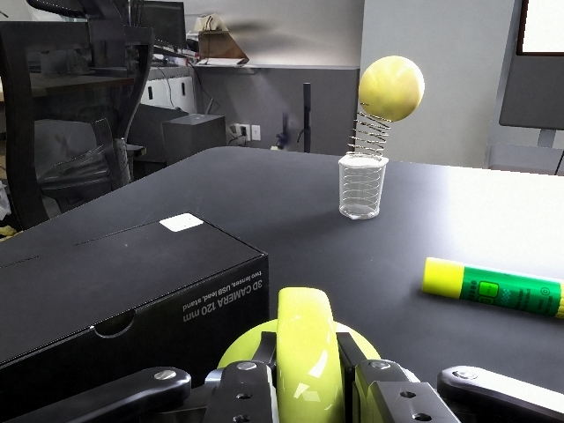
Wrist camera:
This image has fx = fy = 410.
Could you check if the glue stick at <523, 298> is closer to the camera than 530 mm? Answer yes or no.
Yes.
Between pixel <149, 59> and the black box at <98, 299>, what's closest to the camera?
The black box at <98, 299>.
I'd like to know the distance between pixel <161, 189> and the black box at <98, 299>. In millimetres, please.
Approximately 406 mm.
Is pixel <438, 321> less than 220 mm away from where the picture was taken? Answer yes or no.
No.
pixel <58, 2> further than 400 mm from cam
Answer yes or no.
Yes.
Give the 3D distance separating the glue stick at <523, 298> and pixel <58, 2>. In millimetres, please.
Approximately 966 mm.
